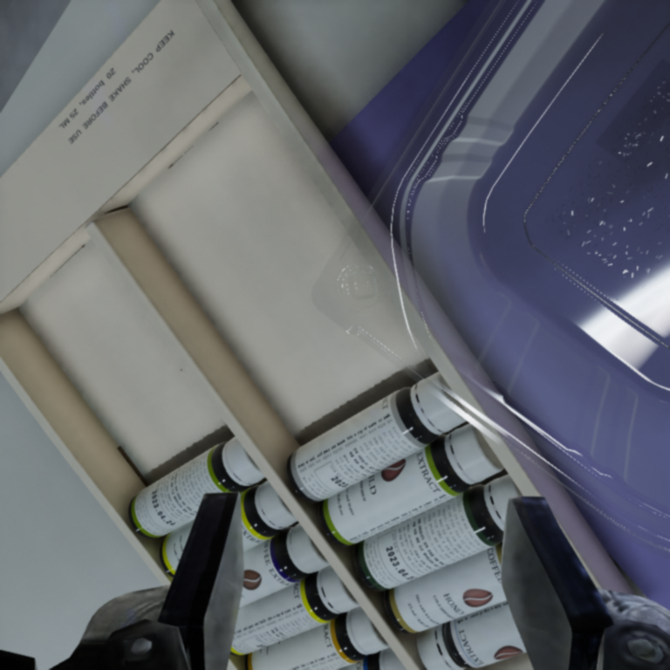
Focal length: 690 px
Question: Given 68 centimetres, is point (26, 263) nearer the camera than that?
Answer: Yes

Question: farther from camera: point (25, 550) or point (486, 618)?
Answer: point (25, 550)

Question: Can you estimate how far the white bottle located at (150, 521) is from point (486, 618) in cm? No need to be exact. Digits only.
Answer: 15

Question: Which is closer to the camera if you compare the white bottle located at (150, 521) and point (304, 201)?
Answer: point (304, 201)

